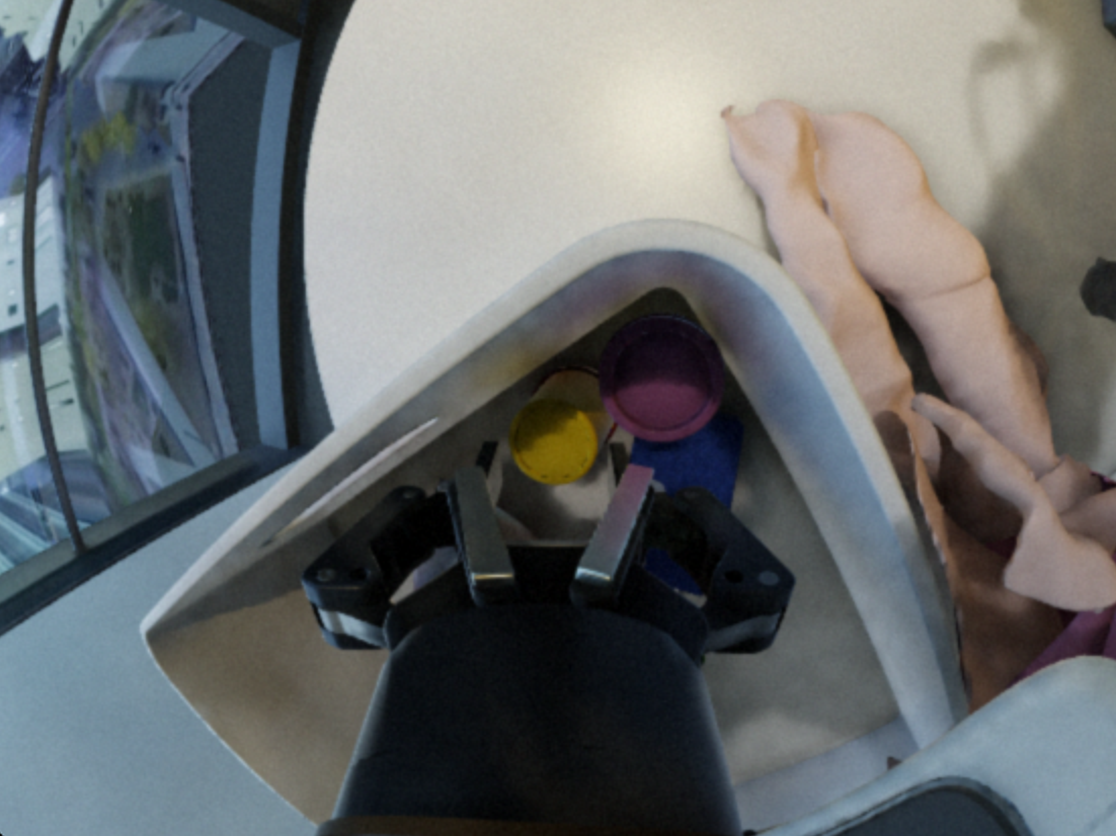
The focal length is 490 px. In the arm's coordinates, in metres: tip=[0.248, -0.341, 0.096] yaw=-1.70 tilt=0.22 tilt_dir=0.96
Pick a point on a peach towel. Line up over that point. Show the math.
Peach towel: at (837, 199)
Going straight down, the gripper lands at: (565, 440)
Offset right in the image: about 0.126 m
Offset up in the image: about 0.122 m
Image right, in the arm's axes = (cos(yaw), sin(yaw)) = (cos(-1.70), sin(-1.70)) = (-0.129, -0.992)
Image up, in the arm's axes = (-sin(yaw), cos(yaw)) = (0.992, -0.129)
Move = offset right * image right + offset up * image up = 0.126 * (-0.129, -0.992) + 0.122 * (0.992, -0.129) = (0.105, -0.141) m
Goal = tip + move = (0.248, -0.341) + (0.105, -0.141) = (0.353, -0.482) m
Distance to move = sqrt(0.105^2 + (-0.141)^2) = 0.176 m
Lined up to begin with (within 0.02 m)? 0.176 >= 0.02, so no
